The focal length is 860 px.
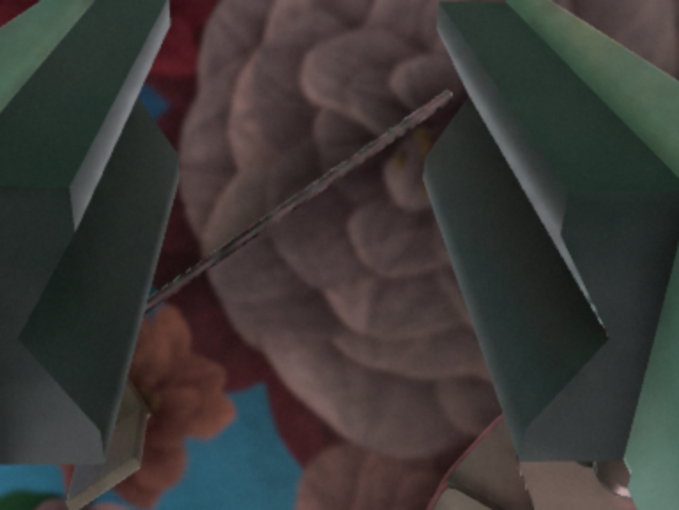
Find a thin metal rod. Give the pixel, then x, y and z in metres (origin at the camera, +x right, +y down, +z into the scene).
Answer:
(398, 130), at (0.010, -0.022, 0.153)

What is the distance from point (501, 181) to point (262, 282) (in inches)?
3.22

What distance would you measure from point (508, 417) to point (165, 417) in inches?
4.17

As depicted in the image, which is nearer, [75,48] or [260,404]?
[75,48]

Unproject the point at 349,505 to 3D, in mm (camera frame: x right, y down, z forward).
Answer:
(2, 45, 155)

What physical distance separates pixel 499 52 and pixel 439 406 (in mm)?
88

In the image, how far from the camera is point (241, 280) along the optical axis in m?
0.158

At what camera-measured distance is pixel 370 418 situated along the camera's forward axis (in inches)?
6.10

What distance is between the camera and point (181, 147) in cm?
16.0

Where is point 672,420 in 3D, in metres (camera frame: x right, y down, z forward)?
(0.021, 0.010, 0.055)

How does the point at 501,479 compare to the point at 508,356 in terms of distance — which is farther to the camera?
the point at 501,479

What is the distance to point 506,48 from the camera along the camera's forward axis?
3.10 inches

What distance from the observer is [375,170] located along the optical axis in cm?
15.6

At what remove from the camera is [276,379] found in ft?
0.515

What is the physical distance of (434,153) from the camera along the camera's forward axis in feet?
0.333

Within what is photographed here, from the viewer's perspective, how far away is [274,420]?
0.157m

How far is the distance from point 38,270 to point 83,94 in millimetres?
17
